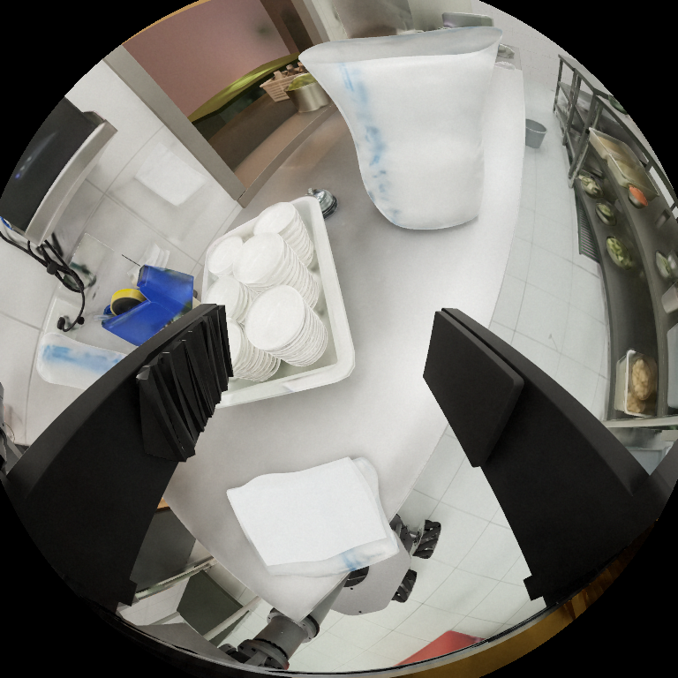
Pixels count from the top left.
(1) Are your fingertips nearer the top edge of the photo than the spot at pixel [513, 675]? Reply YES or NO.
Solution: YES
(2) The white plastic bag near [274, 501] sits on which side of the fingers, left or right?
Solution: Left
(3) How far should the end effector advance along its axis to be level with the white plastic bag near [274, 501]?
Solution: Approximately 12.4 centimetres
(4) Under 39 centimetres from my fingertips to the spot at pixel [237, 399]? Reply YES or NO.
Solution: YES
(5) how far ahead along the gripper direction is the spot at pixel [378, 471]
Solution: Approximately 13.6 centimetres
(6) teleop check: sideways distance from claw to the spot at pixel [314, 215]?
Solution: Left by 2.1 centimetres
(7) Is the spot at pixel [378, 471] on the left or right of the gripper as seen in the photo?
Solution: Right
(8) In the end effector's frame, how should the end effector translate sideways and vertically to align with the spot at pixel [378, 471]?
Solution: Right by 6.4 centimetres, then down by 26.6 centimetres
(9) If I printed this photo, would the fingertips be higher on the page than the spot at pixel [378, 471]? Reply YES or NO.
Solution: YES
